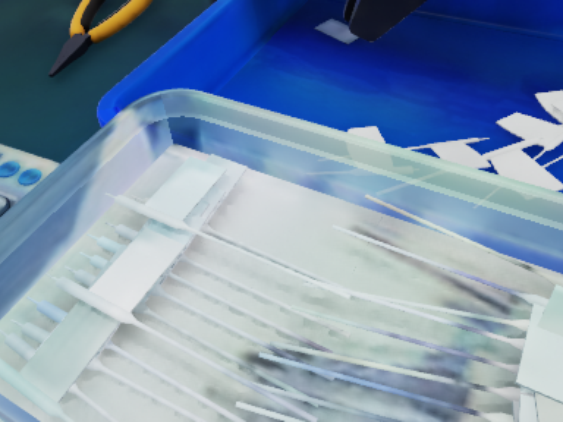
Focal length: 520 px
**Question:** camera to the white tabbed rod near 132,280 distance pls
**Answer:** Approximately 14.0 cm.

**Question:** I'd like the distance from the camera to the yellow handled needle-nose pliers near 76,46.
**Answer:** Approximately 32.3 cm.

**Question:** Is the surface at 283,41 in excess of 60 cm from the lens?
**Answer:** No.

